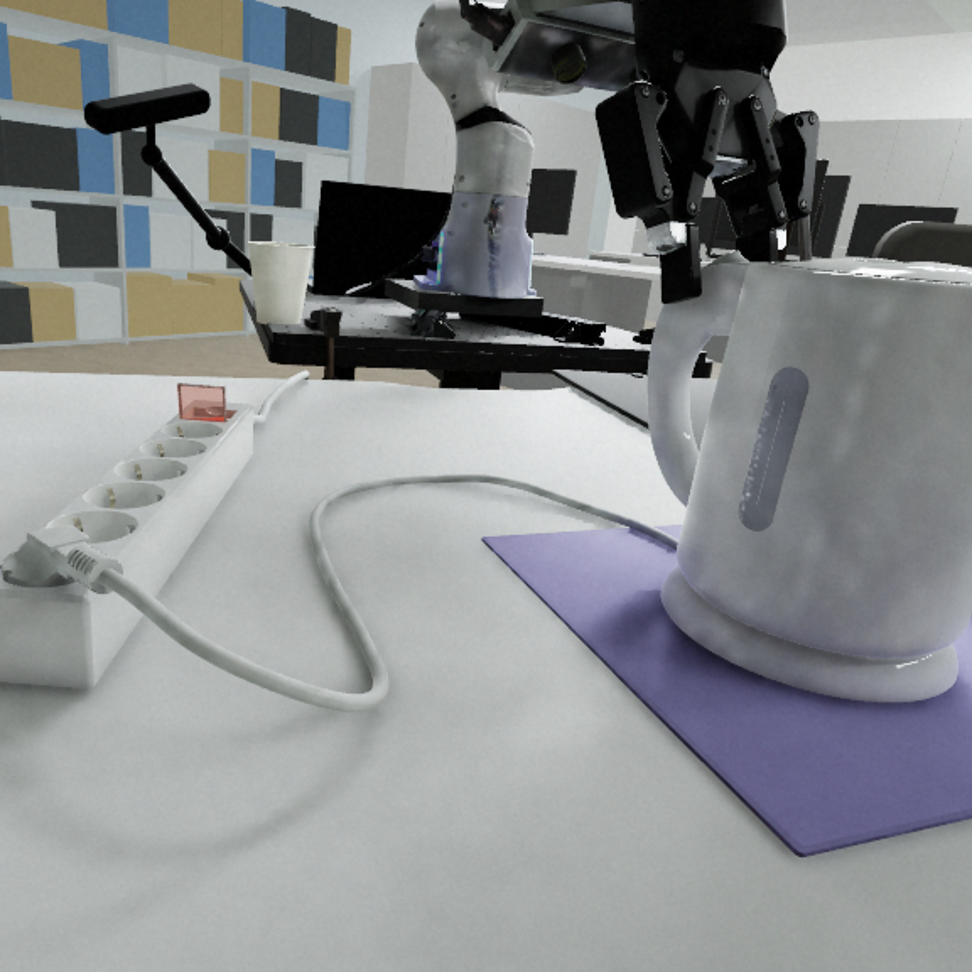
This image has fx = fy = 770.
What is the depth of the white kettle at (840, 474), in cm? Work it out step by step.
Physical size ≈ 16.5 cm
Edge pixels: (832, 652), (851, 258)
Size in the image = √((851 − 832)² + (652 − 258)²) = 394 px
Distance from the camera = focal length × physical size / size in the image = 770 × 16.5 / 394 = 32.2 cm
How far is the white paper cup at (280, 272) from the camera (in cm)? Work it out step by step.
Physical size ≈ 10.6 cm
Edge pixels: (280, 243), (280, 323)
Size in the image = 323 − 243 = 80 px
Distance from the camera = focal length × physical size / size in the image = 770 × 10.6 / 80 = 102.0 cm
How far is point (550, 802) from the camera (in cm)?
26.7
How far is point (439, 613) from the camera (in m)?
0.39
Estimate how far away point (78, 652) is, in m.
0.30
